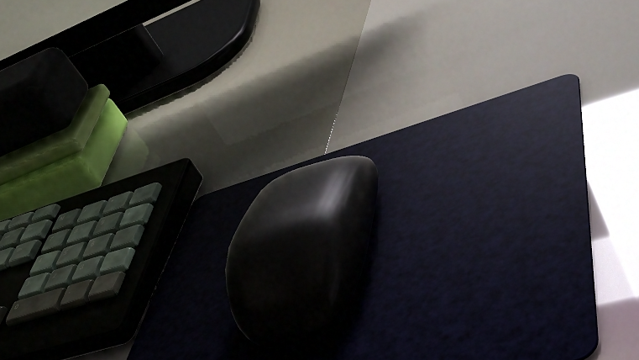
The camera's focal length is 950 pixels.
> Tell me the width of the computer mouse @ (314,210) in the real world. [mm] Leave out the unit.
57
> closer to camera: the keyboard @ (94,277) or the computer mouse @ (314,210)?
computer mouse
